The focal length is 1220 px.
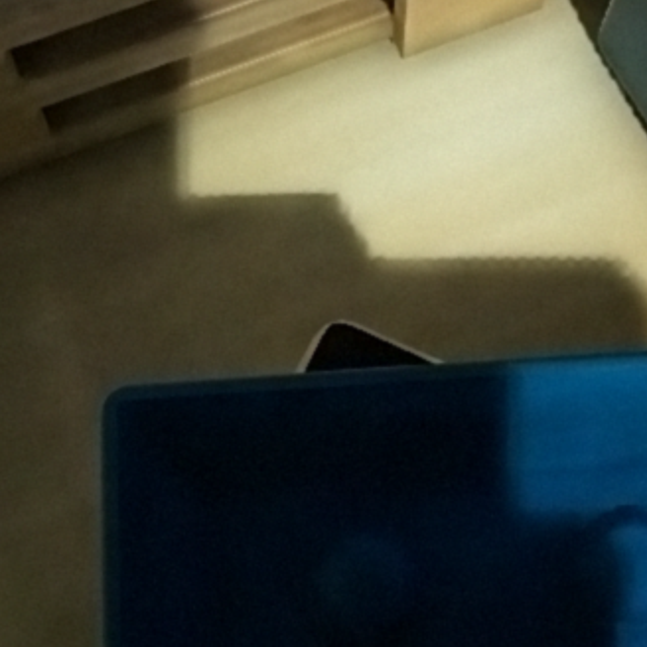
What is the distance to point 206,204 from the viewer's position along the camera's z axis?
0.24 metres

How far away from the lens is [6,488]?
0.22 metres

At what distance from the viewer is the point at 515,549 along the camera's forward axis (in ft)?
0.28

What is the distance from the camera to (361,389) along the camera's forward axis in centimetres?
8.4

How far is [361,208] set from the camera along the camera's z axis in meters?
0.24

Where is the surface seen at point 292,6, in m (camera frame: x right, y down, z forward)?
(-0.005, -0.056, 0.224)

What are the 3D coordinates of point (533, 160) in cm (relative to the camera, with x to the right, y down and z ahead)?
(4.1, -3.2, 24.0)

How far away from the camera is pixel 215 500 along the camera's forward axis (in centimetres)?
8.6

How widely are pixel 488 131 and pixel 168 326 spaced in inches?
2.87

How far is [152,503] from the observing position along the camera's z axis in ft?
0.28

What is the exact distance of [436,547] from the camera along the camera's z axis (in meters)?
0.08

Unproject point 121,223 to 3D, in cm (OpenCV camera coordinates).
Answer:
(-3.8, -1.9, 23.8)

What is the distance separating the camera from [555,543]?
8.4 cm
